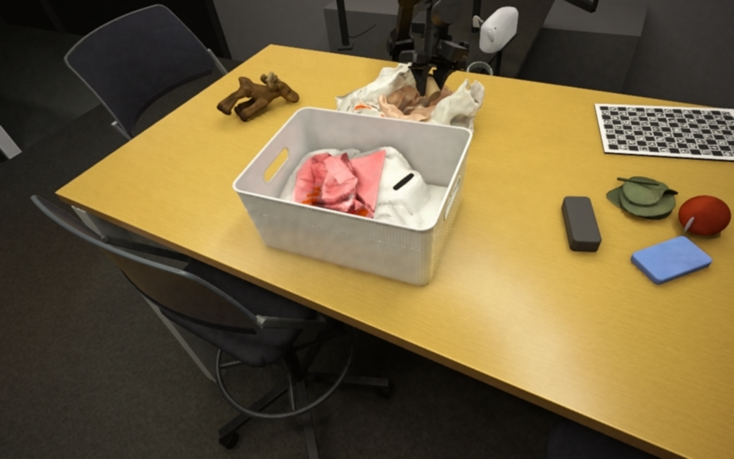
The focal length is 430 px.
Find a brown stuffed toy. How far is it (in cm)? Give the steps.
Position in the image: (279, 87)
Endpoints: (217, 108), (285, 83)
Apparent span = sqrt((285 - 217)^2 + (108 - 83)^2) = 72 px
Actual span: about 20.7 cm
Distance = focal length * actual span / apparent span = 430 * 20.7 / 72 = 123.6 cm
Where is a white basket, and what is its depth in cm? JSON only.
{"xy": [390, 249], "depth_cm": 73.9}
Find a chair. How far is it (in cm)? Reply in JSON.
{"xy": [247, 320], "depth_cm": 84.5}
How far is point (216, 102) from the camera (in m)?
1.366
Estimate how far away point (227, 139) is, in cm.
121.0
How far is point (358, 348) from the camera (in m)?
1.837
